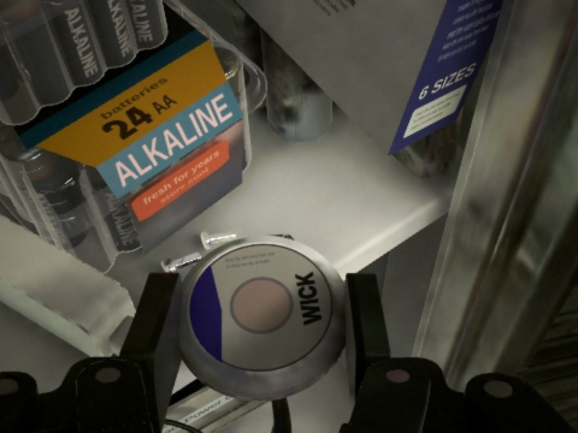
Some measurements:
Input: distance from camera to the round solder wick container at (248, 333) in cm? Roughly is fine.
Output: 20
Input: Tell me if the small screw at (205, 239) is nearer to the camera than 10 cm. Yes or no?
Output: no
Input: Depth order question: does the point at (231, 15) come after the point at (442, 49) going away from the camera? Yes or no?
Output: yes
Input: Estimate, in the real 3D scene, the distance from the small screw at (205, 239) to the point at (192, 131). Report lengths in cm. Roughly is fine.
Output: 4
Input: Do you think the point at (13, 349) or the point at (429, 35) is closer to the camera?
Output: point at (429, 35)
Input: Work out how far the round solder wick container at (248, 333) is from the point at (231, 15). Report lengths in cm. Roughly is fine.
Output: 11
